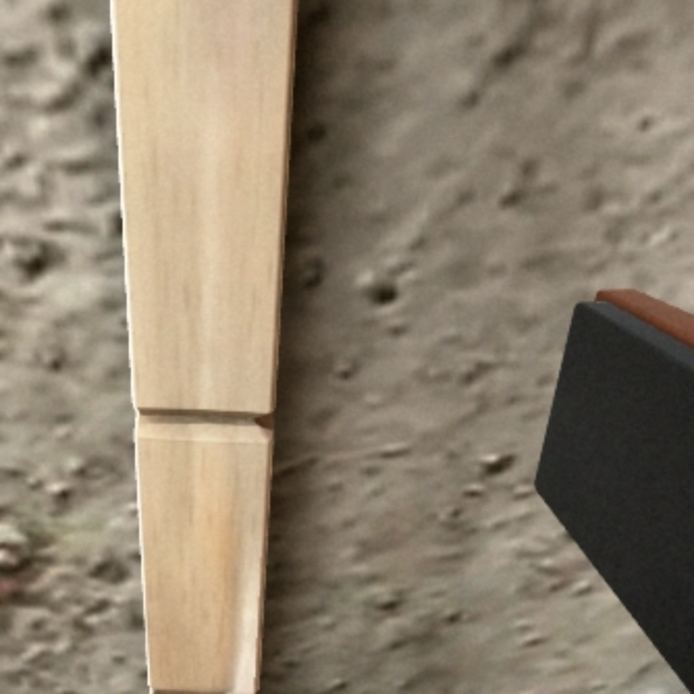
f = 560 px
Question: Range to the spot at pixel (545, 366)?
[A] 140 mm [B] 232 mm [C] 85 mm
Answer: A

Question: How far away from the viewer does the spot at pixel (543, 9) sit?
[A] 107 mm [B] 163 mm
Answer: A

Question: Which is the more distant of the spot at pixel (559, 144) and the spot at pixel (481, 555)?
[A] the spot at pixel (481, 555) [B] the spot at pixel (559, 144)
Answer: A

Question: So how far away from us is the spot at pixel (129, 445) in this picture?
[A] 127 mm [B] 71 mm
Answer: A

Question: What distance is the spot at pixel (104, 379) from the camera at?
[A] 119 mm [B] 65 mm
Answer: A

Question: Estimate the distance from the camera to the spot at pixel (520, 239).
[A] 252 mm [B] 504 mm [C] 1010 mm [D] 126 mm
Answer: D

